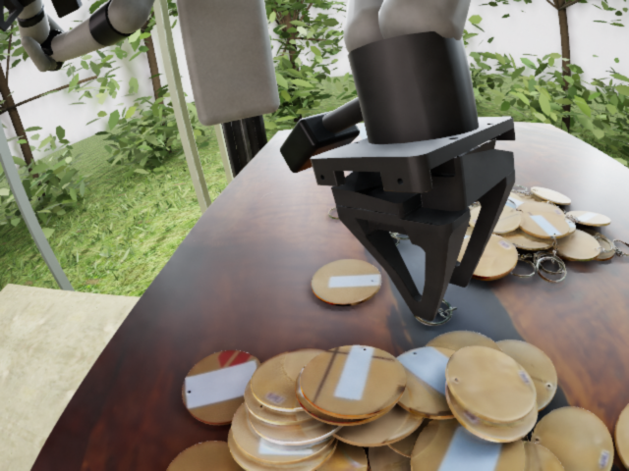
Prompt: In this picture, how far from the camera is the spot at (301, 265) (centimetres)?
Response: 25.7 centimetres

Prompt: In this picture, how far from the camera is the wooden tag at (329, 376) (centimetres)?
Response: 14.3 centimetres

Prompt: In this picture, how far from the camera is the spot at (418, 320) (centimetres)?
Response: 18.9 centimetres

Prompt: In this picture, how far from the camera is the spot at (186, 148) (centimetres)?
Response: 137.4 centimetres

